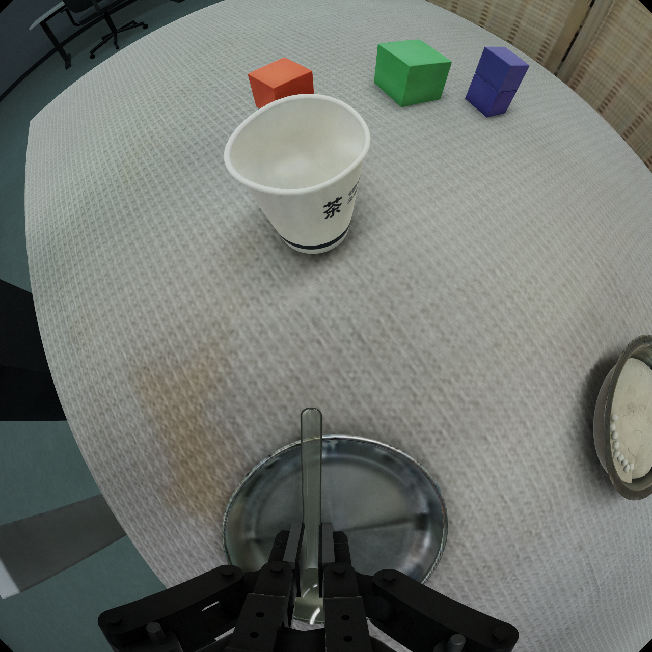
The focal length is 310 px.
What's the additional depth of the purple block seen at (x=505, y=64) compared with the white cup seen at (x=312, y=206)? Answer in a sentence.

I'd say 2.7 centimeters.

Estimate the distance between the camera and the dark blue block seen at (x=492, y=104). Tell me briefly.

Estimated at 22.6 centimeters.

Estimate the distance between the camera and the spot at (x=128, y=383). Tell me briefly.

Close to 19.6 centimeters.

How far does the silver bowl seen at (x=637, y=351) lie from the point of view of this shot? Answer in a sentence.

Its depth is about 16.3 centimeters.

